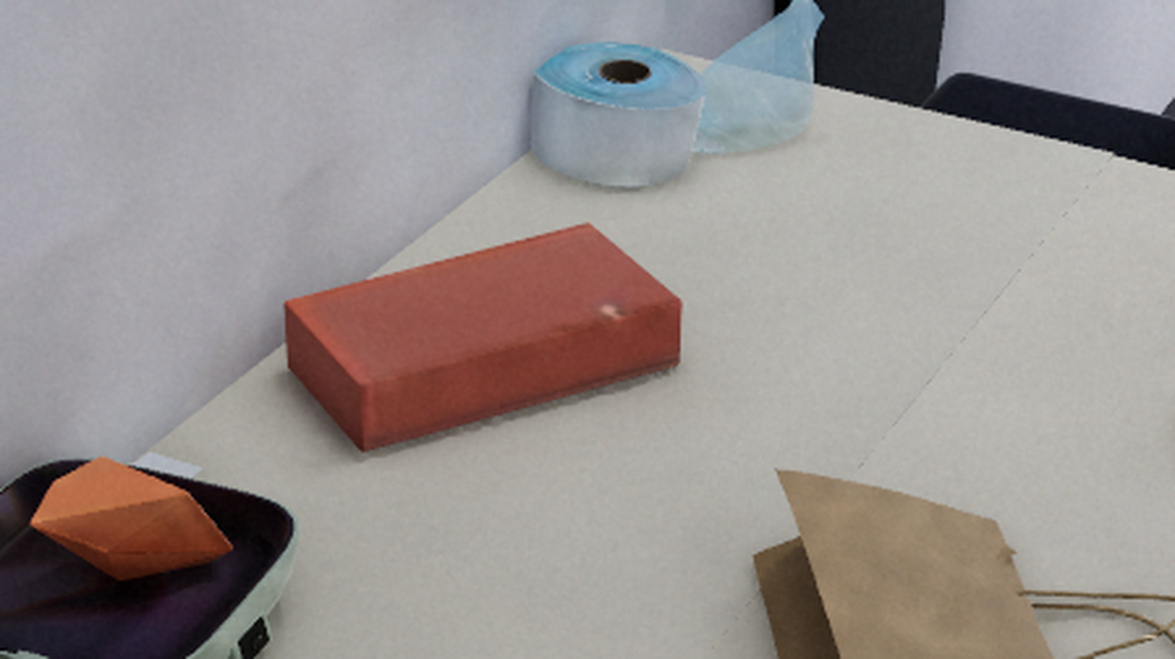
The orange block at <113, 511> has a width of 6cm.
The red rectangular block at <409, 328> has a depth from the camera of 161cm.
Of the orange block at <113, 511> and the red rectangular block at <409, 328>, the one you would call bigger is the red rectangular block.
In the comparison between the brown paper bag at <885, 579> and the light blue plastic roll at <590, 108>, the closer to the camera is the brown paper bag.
